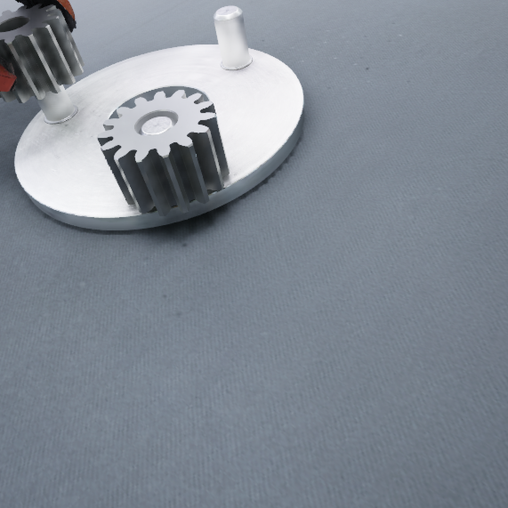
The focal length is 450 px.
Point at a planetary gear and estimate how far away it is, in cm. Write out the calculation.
Position in the image: (161, 172)
Edge pixels: (110, 169), (222, 137)
Size in the image = √((222 − 110)² + (169 − 137)²) = 116 px
Real size ≈ 4.1 cm
Distance = focal length × real size ÷ size in the image = 450 × 4.1 ÷ 116 = 15.9 cm
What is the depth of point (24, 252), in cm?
17.5
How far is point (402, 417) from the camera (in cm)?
11.3
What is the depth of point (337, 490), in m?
0.10
